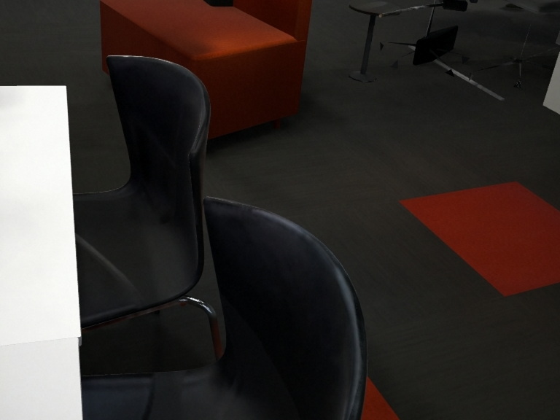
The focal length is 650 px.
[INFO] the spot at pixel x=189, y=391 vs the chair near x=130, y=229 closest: spot at pixel x=189, y=391
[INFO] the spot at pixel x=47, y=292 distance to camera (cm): 79.8
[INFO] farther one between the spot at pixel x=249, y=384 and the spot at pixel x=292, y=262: spot at pixel x=249, y=384
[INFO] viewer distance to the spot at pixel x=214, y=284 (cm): 199.2
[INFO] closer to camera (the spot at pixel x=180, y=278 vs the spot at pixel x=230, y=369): spot at pixel x=230, y=369
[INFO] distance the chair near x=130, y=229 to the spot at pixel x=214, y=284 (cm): 63.0
